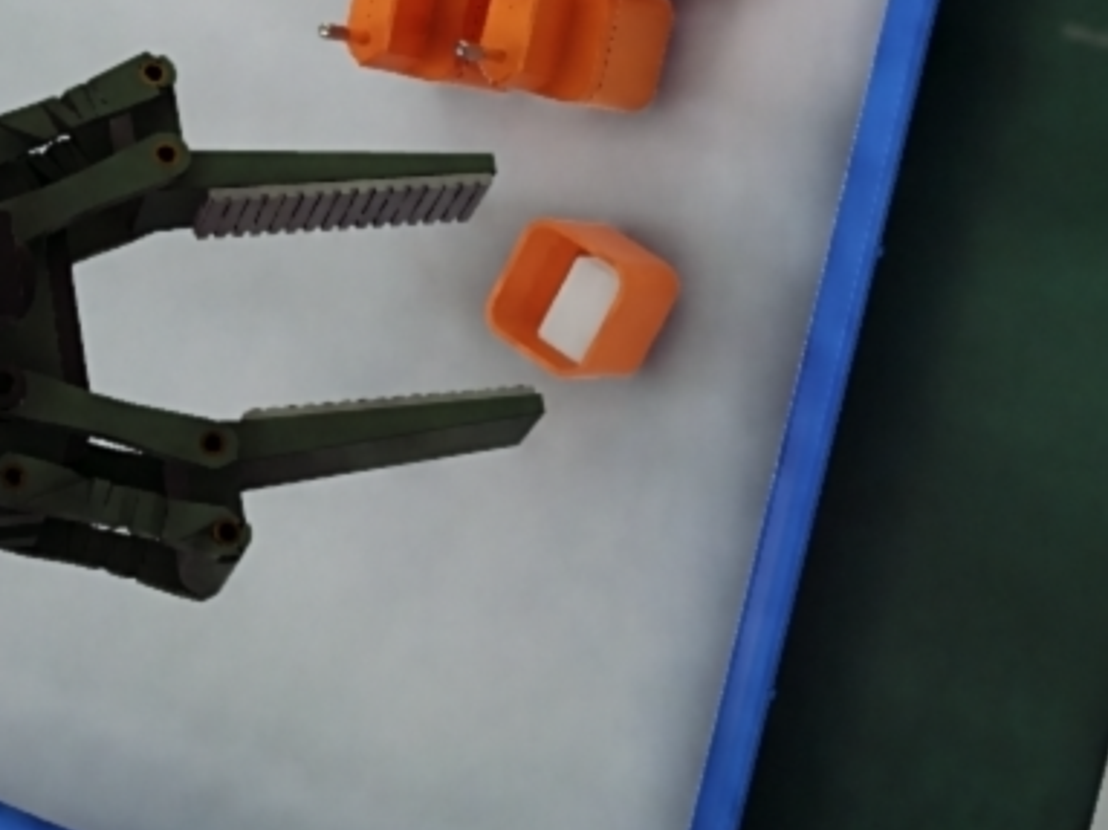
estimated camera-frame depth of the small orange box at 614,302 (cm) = 72
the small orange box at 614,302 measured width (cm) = 4
